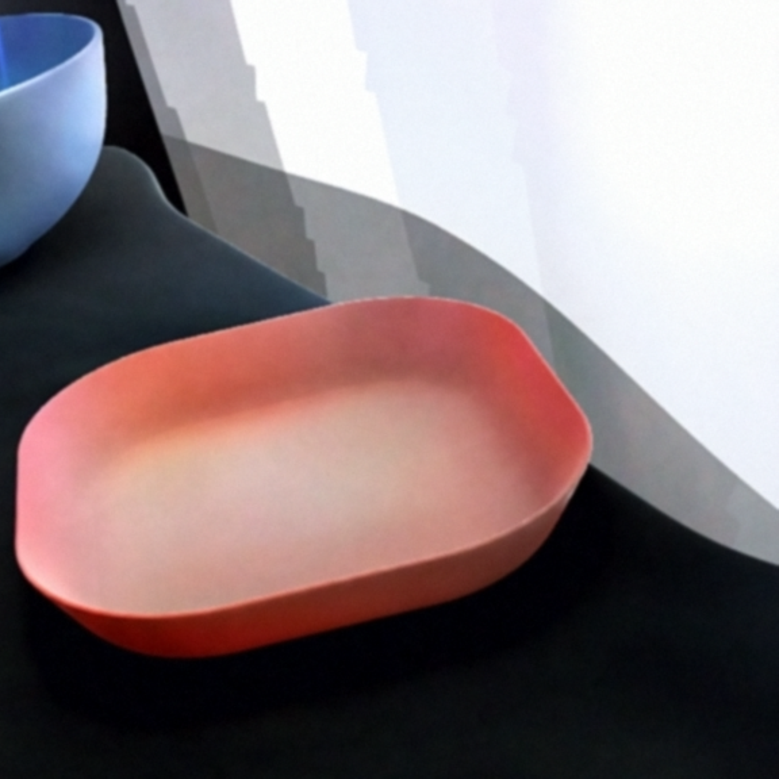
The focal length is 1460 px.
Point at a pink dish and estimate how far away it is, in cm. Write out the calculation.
Position in the image: (198, 532)
Opposite edges: (14, 542), (579, 407)
Span in the image = √((579 − 14)² + (542 − 407)²) = 581 px
Real span ≈ 13.6 cm
Distance from the camera = focal length × real span ÷ span in the image = 1460 × 13.6 ÷ 581 = 34.2 cm
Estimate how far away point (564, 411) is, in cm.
34.3
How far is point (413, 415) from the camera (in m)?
0.389
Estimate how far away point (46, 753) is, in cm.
30.0
